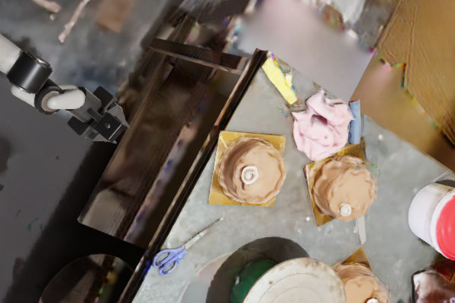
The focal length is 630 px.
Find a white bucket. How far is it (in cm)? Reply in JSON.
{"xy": [428, 207], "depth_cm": 161.7}
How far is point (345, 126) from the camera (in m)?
1.501
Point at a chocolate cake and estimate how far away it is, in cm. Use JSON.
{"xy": [263, 174], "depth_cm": 137.8}
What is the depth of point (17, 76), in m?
1.140
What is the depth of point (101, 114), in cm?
126.7
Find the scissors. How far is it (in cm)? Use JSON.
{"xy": [195, 239], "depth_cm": 139.1}
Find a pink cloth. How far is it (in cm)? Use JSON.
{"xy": [328, 125], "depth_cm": 148.7}
